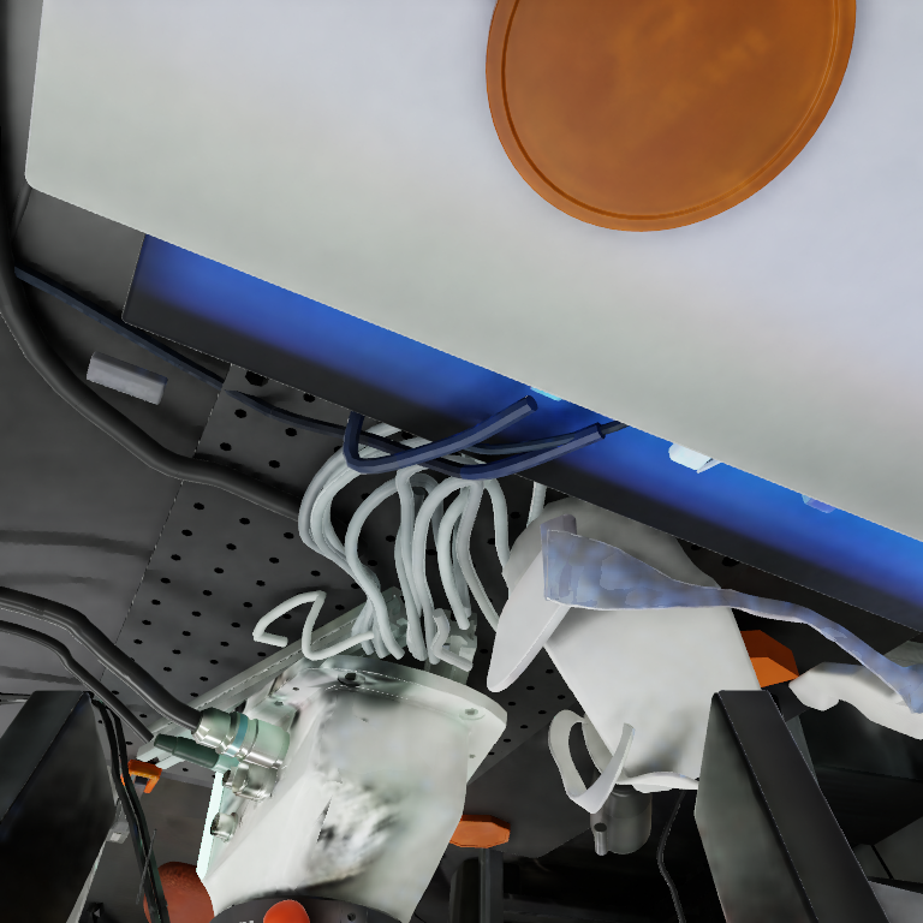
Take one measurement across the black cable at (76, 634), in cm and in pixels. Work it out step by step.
Actual size ≈ 12.9 cm
Edges: (6, 587), (200, 716)
Apparent size = √((200 - 6)² + (716 - 587)²) = 233 px
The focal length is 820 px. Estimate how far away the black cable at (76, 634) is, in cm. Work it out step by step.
Distance from the camera = focal length · actual size / apparent size = 820 · 12.9 / 233 = 45.4 cm
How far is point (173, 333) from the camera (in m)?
0.260
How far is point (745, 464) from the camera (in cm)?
22.9
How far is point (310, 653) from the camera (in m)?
0.469
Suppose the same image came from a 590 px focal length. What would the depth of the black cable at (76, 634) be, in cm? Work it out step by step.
Distance from the camera = focal length · actual size / apparent size = 590 · 12.9 / 233 = 32.7 cm
